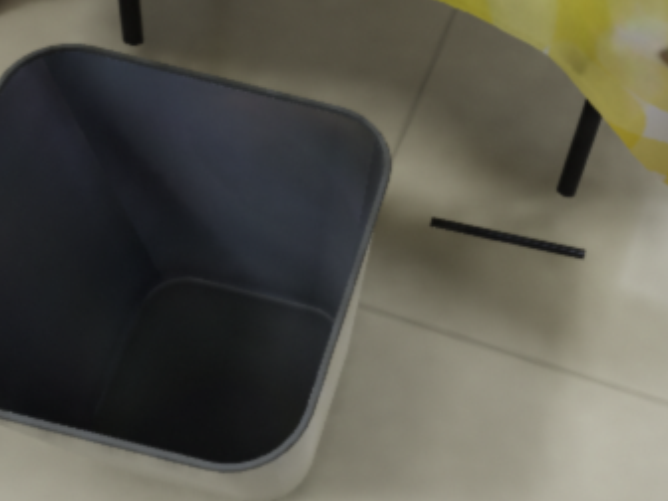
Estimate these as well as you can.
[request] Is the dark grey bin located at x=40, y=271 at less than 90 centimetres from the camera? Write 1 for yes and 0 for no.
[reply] 1
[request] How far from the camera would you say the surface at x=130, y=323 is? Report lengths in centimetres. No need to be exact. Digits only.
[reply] 76
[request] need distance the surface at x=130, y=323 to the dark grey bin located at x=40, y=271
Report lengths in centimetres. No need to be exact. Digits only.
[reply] 13
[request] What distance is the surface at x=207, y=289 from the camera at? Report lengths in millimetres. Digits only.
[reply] 777
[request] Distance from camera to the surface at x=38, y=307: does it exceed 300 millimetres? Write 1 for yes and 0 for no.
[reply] 1
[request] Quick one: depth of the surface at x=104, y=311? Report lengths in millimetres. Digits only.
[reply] 725
